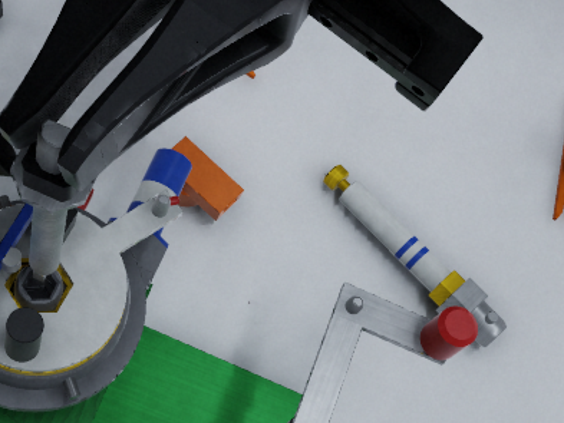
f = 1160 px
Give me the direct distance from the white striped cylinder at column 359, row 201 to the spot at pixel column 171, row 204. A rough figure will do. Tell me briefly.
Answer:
Roughly 16 cm in a straight line.
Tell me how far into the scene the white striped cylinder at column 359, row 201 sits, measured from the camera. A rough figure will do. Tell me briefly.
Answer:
Roughly 55 cm.
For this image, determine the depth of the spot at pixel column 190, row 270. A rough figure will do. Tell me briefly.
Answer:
Depth: 53 cm.
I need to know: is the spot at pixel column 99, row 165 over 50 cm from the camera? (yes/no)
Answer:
No
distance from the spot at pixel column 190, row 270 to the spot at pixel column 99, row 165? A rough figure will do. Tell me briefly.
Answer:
About 24 cm, straight-line.
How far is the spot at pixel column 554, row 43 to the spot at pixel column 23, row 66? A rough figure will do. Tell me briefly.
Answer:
~28 cm
